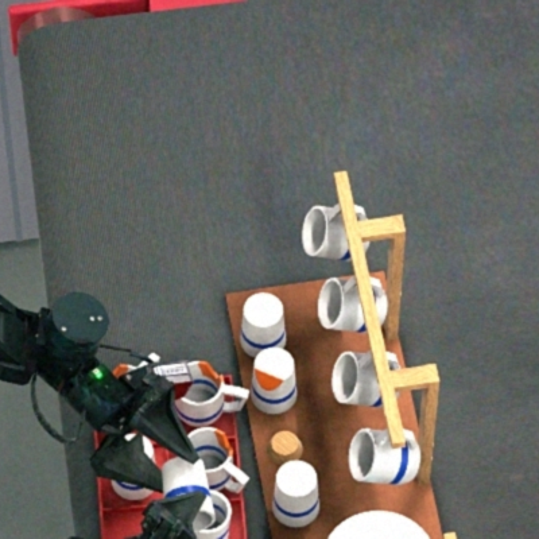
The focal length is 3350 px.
Tell me how wide the tumbler near (274, 379) is. (Unit: meters) Answer in JSON.

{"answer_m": 0.05}

What's the straight distance from the tumbler near (274, 379) over to the cup near (371, 458) in meters? Answer in JSON.

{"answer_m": 0.18}

